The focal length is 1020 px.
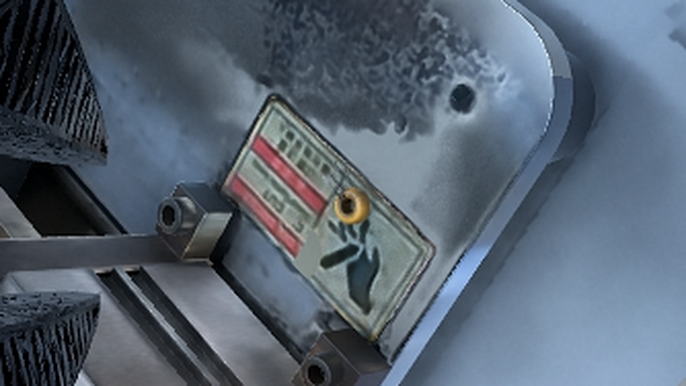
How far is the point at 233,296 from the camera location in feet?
0.975

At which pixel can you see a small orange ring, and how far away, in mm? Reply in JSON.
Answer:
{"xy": [360, 218], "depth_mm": 272}

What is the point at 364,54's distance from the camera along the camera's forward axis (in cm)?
27.6

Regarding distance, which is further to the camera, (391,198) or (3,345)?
(391,198)

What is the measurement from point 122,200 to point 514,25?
5.89 inches

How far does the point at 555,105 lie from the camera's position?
0.242 metres

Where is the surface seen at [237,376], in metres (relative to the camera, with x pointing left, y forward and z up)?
(0.027, 0.265, -0.047)

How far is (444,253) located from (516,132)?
1.45 inches

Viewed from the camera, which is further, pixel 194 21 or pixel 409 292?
pixel 194 21

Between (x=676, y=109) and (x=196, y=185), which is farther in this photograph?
(x=196, y=185)

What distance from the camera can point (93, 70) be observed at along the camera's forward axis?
1.131 ft

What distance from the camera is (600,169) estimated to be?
0.282 meters

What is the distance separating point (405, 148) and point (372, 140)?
1.1cm

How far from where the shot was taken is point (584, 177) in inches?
11.21

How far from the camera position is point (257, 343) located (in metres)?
0.282

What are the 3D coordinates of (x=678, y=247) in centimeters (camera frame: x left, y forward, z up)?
(-9.1, 26.7, -1.5)

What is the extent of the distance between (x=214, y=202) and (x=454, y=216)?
3.07 inches

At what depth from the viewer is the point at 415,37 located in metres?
0.266
